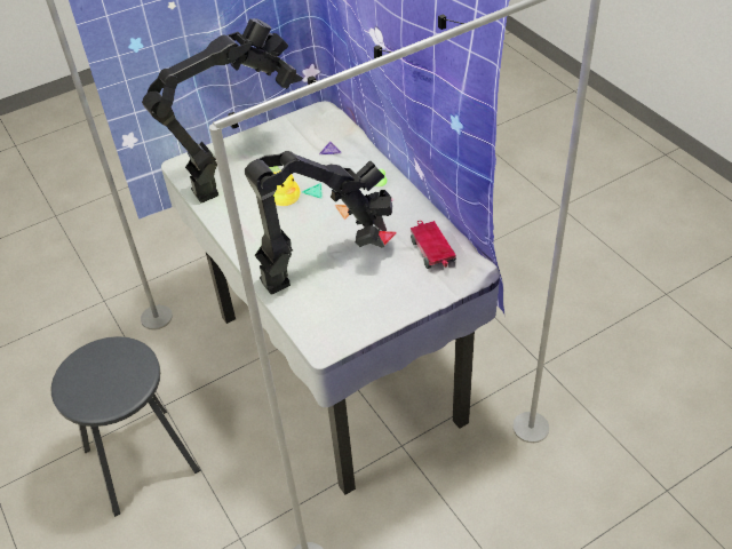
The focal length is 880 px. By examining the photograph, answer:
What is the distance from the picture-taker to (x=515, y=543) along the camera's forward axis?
2.669 metres

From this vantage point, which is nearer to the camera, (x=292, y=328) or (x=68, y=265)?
(x=292, y=328)

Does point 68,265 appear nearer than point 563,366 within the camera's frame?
No

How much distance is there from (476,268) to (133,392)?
1.053 m

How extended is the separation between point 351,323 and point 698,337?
150.1 cm

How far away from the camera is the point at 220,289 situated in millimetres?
3206

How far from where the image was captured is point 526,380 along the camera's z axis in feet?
10.128

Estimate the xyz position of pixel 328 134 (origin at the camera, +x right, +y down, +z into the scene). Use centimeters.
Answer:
(-12.3, -46.2, 290.5)

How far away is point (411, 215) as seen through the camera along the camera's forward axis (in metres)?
2.612

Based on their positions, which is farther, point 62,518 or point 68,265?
point 68,265

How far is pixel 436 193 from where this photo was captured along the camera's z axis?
2559mm

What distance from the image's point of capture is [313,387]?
2.324 m

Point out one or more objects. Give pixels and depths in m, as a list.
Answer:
- red toy cart (434,238): 2.482 m
- stool (108,387): 2.579 m

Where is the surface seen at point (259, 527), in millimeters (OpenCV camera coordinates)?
(-333, 790, 2747)

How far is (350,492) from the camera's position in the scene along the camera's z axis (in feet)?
9.242

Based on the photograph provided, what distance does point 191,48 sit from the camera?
8.696 ft

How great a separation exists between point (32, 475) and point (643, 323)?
2.202m

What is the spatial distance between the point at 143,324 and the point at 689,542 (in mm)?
2039
